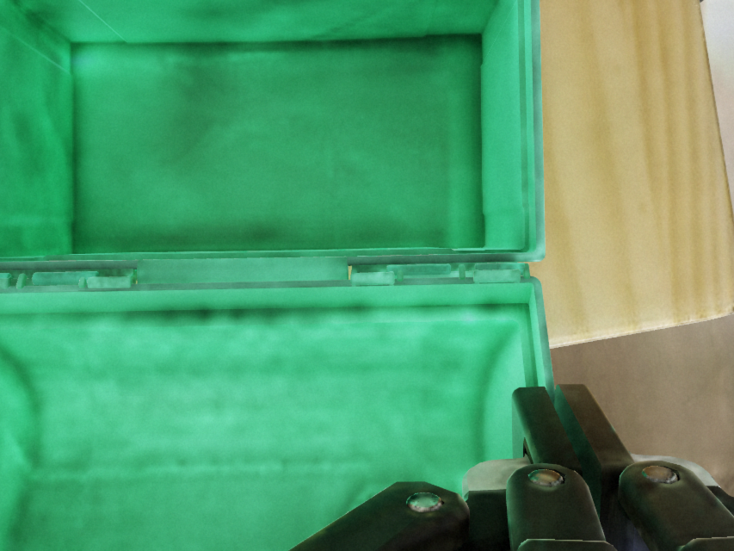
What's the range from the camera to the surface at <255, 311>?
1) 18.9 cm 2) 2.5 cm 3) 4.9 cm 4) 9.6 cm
1
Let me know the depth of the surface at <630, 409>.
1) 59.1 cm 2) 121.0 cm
2
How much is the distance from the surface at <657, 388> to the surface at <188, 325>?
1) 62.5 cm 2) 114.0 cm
2
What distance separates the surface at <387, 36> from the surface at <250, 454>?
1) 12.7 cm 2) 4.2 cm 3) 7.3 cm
1
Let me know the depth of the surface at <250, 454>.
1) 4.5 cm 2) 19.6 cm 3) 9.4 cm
2
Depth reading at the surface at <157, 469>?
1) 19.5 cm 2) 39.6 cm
1
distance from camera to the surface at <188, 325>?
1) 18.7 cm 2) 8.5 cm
1
